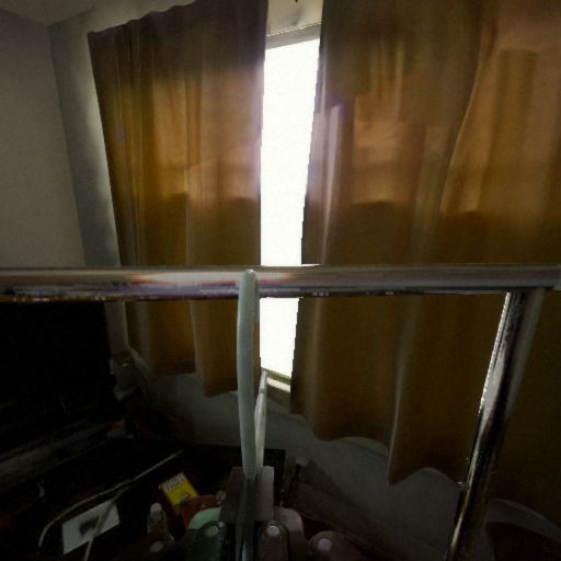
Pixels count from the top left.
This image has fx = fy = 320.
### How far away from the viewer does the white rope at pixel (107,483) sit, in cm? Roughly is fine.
The camera sees the white rope at pixel (107,483) at a depth of 135 centimeters.

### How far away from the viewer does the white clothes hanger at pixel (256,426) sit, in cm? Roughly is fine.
The camera sees the white clothes hanger at pixel (256,426) at a depth of 20 centimeters.

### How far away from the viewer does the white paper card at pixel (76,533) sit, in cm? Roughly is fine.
The camera sees the white paper card at pixel (76,533) at a depth of 117 centimeters.

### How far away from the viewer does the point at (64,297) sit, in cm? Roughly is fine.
The camera sees the point at (64,297) at a depth of 20 centimeters.

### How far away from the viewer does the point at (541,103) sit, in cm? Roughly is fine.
The camera sees the point at (541,103) at a depth of 76 centimeters.

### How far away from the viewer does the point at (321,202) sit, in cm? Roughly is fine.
The camera sees the point at (321,202) at a depth of 110 centimeters.

